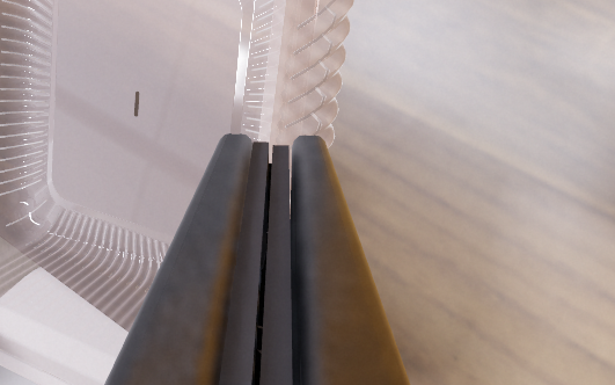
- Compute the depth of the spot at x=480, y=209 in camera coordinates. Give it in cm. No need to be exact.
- 17 cm
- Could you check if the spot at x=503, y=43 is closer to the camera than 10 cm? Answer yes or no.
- no
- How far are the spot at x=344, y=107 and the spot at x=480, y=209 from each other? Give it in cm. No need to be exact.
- 4 cm
